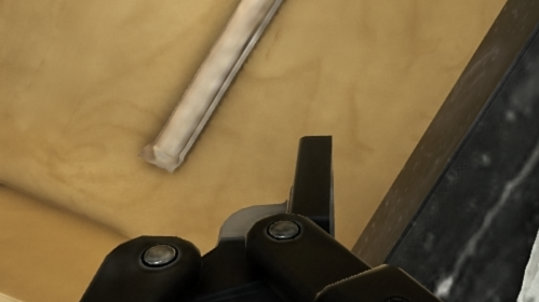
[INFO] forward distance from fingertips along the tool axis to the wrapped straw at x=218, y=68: 20.4cm
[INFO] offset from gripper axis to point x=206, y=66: left: 10.5cm, down: 4.6cm
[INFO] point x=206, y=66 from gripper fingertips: 23.5cm
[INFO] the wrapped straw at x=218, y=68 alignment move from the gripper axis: left: 9.9cm, down: 4.7cm
